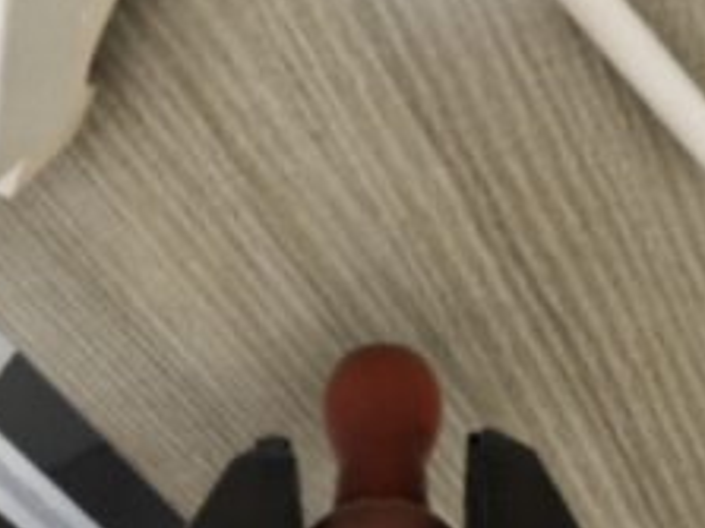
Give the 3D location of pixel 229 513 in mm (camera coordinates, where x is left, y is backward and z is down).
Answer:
(18, -117, 37)

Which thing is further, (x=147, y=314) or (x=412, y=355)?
(x=147, y=314)

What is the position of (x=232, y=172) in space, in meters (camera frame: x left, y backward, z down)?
(0.024, -0.161, -0.019)

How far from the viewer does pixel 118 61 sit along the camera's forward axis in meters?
0.151

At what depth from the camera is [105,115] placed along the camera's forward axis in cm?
15.6

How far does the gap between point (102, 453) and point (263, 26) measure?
45.0cm

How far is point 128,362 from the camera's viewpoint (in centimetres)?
18.6

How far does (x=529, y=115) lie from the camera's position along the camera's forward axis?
152 mm

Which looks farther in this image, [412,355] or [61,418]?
[61,418]

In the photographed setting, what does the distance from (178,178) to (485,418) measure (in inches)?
3.65

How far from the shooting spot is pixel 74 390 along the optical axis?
19.1cm

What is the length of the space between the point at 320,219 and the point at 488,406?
0.064m

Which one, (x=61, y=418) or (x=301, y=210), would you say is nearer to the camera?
(x=301, y=210)

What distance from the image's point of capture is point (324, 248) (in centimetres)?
16.9

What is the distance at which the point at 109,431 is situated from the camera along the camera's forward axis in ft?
0.647

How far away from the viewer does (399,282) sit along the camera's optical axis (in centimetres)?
17.2

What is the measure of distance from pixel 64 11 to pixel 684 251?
0.426ft
